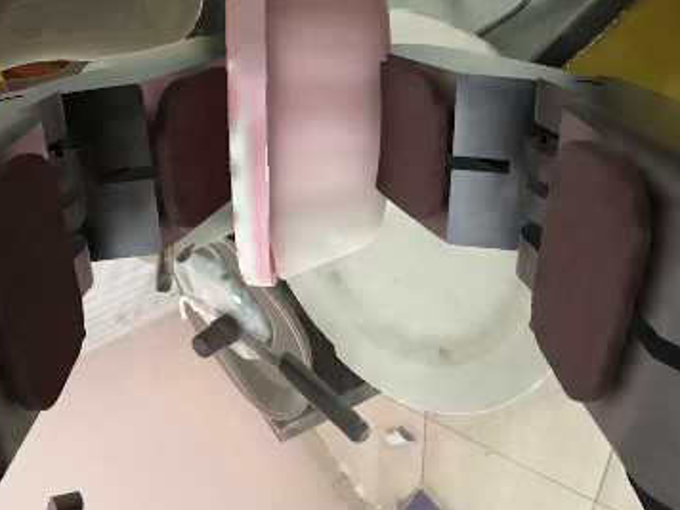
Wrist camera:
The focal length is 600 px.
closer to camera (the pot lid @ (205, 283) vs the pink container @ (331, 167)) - The pink container.
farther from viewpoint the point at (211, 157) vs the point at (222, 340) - The point at (222, 340).
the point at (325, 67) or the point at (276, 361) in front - The point at (325, 67).
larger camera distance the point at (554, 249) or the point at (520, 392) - The point at (520, 392).
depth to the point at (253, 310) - 51.4 centimetres.
